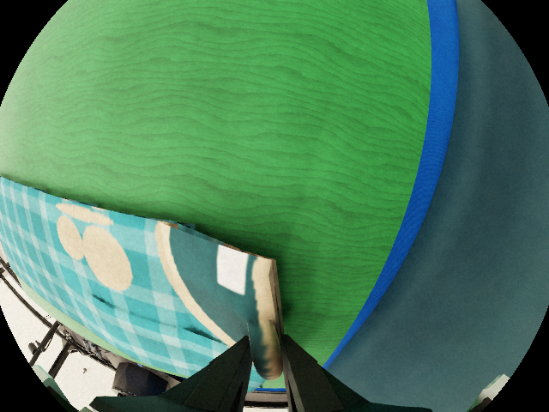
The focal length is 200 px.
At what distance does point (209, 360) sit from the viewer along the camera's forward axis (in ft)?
0.368

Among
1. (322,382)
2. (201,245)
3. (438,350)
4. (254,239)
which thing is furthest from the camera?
(438,350)

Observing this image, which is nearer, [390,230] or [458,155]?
[390,230]

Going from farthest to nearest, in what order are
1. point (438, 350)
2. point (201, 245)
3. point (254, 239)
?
point (438, 350), point (254, 239), point (201, 245)

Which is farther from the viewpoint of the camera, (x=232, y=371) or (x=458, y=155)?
(x=458, y=155)

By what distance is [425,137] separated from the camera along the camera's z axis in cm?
17.3

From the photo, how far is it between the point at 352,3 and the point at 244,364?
0.601 ft

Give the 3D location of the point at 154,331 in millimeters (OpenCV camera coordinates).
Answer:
(-85, 89, 106)

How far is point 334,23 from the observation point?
2.68 inches

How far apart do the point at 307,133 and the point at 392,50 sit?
0.072 meters

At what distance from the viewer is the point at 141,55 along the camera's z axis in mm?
67

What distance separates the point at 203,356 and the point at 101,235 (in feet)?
0.355

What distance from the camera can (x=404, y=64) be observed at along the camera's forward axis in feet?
0.247

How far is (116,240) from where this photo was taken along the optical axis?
0.290 feet

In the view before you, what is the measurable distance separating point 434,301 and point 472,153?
176 millimetres

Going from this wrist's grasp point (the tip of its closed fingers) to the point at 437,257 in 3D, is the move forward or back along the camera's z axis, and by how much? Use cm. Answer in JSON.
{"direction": "forward", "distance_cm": 8.9}

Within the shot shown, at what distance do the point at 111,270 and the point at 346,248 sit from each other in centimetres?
14.7

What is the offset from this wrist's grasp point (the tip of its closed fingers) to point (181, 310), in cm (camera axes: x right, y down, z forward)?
(-5.3, -1.0, 1.5)

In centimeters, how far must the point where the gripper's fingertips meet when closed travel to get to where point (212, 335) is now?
4.1

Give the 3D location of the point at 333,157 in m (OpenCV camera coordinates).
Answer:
(0.028, -0.023, 0.092)

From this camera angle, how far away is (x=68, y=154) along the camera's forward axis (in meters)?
0.078

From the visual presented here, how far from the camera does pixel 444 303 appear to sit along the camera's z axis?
0.495 ft

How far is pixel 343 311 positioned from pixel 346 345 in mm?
240

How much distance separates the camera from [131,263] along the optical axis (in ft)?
0.305

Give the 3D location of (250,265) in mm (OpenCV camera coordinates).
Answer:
(-9, 23, 74)

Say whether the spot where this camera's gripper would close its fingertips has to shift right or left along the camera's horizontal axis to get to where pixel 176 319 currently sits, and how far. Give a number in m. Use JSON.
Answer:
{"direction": "left", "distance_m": 0.060}
